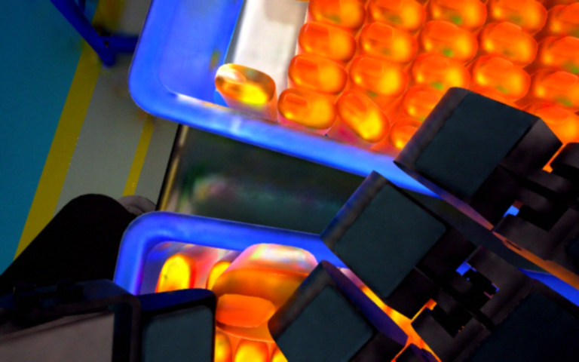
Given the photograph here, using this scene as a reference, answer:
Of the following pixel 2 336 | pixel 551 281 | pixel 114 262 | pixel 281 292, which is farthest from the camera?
pixel 114 262

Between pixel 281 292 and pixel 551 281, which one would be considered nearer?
pixel 281 292

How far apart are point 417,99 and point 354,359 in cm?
17.5

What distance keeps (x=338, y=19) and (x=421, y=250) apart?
19.5cm

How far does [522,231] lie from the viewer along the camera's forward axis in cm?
7.2

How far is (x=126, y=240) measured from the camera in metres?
0.21

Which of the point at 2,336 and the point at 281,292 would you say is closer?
the point at 2,336

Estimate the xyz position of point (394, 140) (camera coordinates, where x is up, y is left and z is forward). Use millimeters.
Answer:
(27, -70, 215)

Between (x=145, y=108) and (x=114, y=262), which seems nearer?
(x=145, y=108)

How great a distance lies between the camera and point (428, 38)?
8.61 inches

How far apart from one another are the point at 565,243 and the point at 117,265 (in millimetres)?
222

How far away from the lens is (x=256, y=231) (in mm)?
207

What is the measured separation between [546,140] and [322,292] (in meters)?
0.06

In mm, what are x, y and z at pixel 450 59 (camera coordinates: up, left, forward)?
(84, -111, 222)

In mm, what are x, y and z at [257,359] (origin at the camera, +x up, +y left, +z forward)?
(-113, 20, 204)

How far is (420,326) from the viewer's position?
7.8 centimetres

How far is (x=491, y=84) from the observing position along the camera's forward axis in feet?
0.71

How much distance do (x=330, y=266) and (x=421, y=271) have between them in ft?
0.08

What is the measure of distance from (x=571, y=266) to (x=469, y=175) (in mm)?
25

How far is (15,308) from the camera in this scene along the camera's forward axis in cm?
6.5

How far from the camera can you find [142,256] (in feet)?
0.68

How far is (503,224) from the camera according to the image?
0.250 ft

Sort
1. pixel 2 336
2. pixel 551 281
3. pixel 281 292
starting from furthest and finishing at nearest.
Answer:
pixel 551 281, pixel 281 292, pixel 2 336
